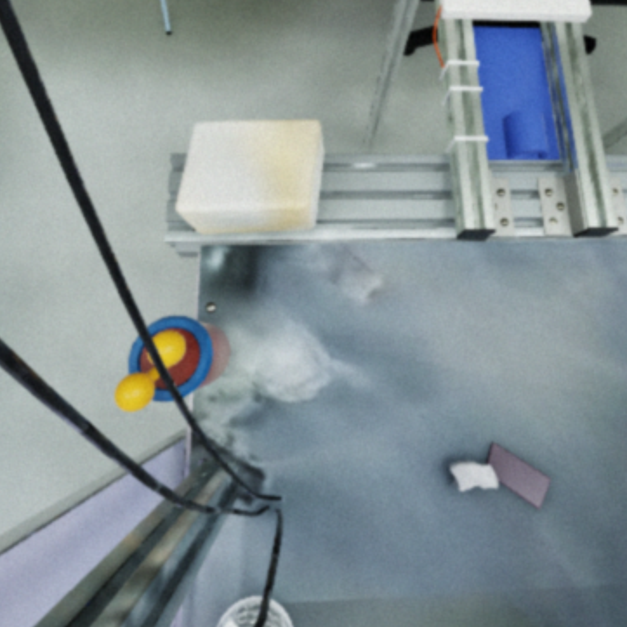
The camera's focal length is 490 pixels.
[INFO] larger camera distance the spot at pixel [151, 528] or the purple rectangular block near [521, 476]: the purple rectangular block near [521, 476]
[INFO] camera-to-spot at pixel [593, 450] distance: 454 millimeters
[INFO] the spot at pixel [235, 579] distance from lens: 452 millimeters
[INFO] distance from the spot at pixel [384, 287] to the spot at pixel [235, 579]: 264 millimeters
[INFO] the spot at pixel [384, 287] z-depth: 463 millimeters
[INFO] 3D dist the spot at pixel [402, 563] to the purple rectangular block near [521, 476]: 123 millimeters
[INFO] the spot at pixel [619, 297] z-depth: 461 millimeters
